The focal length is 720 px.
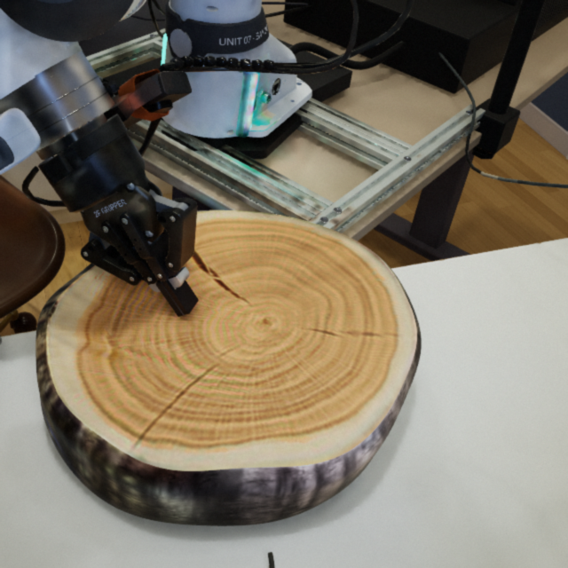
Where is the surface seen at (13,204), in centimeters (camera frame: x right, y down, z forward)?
(-47.9, -14.1, 127.2)

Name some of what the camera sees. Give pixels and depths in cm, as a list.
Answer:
- log print round cushion (264, 358): 61.6 cm

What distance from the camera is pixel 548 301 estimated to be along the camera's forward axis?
32.91 inches

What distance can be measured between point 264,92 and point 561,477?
1.895 ft

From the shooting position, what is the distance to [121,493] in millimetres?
552

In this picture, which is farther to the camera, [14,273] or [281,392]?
[14,273]

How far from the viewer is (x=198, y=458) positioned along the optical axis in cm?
53.1

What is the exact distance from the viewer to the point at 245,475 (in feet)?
1.74

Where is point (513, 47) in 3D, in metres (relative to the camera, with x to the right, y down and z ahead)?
(0.324, -0.334, 1.013)

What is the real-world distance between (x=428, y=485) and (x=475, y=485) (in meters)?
0.04

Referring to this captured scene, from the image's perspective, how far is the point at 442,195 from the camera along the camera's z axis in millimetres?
1865

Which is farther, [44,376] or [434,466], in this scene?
[434,466]

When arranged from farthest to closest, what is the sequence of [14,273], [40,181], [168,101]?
[40,181] > [14,273] > [168,101]

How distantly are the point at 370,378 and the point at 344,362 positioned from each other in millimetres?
27

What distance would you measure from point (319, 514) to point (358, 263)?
250 mm

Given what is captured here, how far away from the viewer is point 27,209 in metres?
1.26

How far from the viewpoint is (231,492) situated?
21.00 inches

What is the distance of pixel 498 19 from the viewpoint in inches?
45.93
